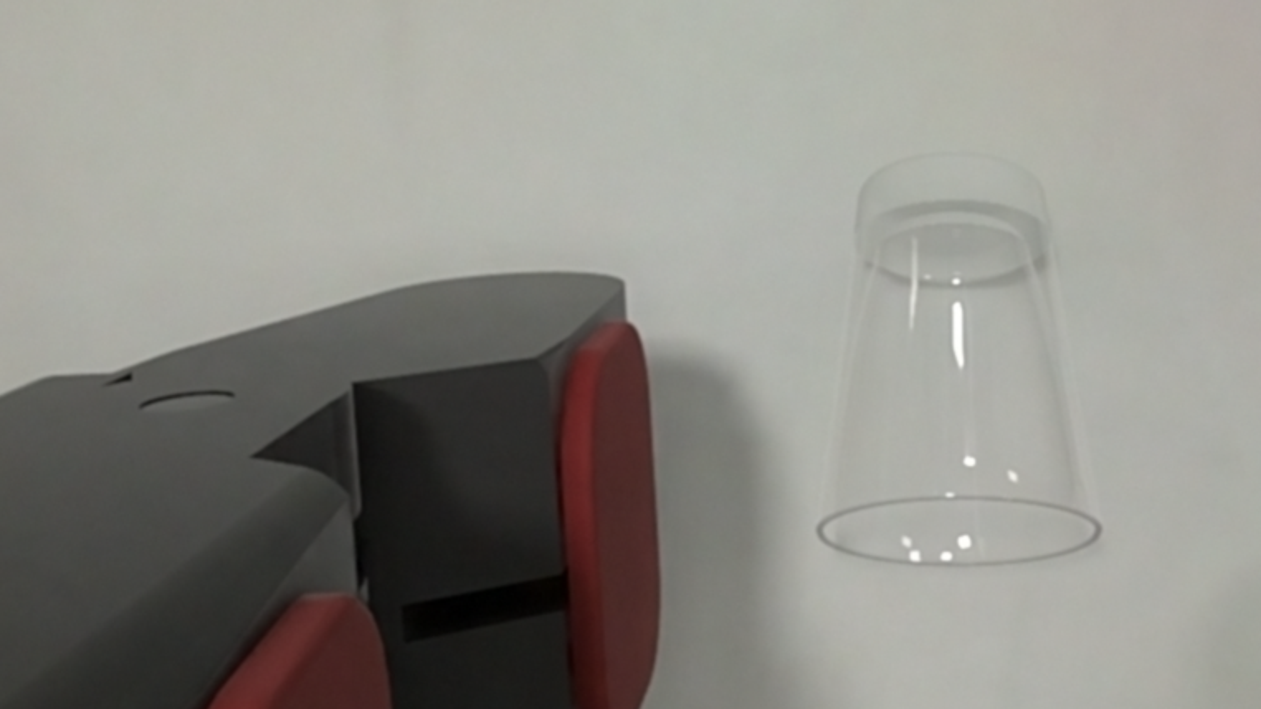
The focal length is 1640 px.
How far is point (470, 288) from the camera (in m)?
0.164
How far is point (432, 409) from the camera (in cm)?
12.4
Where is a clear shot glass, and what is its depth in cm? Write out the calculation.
Pixel: (965, 298)
Edges: (959, 152), (959, 564)
Span in pixels = 564 - 152 = 412 px
Real span ≈ 5.2 cm
Depth = focal length · real span / span in pixels = 1640 · 5.2 / 412 = 20.7 cm
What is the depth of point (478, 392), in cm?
12.5
